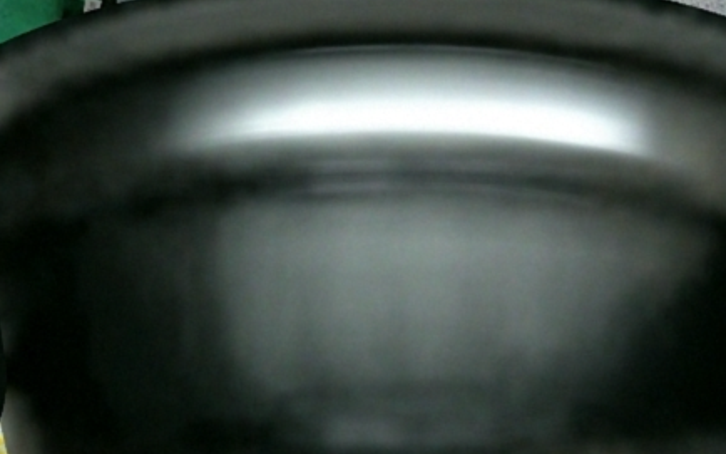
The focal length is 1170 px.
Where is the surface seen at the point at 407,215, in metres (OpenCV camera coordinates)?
(0.004, -0.001, 0.106)

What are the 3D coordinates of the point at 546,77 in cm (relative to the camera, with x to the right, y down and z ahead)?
(1.7, -1.4, 10.8)

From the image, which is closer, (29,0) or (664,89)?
(664,89)

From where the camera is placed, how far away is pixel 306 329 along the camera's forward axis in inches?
4.19

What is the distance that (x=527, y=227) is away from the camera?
0.107 m

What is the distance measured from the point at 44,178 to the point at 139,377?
0.90 inches

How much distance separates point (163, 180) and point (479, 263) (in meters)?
0.031

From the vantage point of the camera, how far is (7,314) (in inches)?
5.03

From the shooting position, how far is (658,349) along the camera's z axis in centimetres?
11.1

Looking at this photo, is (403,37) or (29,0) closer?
(403,37)

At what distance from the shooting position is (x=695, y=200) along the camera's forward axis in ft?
0.370

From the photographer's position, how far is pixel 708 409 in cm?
11.5

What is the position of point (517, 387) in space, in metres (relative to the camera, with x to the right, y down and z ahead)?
(0.014, 0.015, 0.106)

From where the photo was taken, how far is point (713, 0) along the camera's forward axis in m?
0.657

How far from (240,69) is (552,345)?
0.039m

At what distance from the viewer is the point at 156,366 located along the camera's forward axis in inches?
4.39

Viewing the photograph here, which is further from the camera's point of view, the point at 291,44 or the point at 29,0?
the point at 29,0

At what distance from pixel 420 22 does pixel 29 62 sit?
38 mm

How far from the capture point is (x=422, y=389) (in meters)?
0.105
